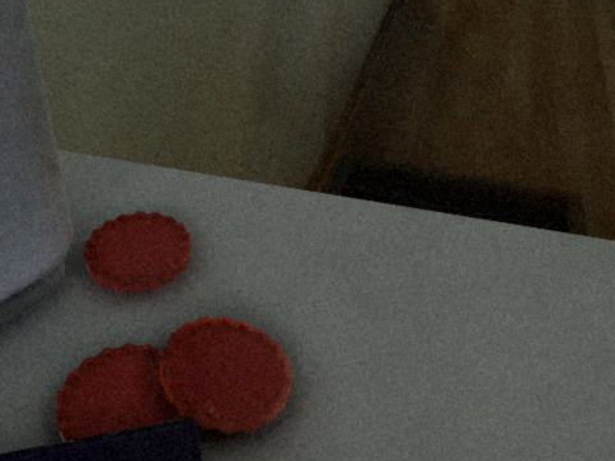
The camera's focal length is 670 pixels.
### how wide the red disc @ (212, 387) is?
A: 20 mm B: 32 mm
B

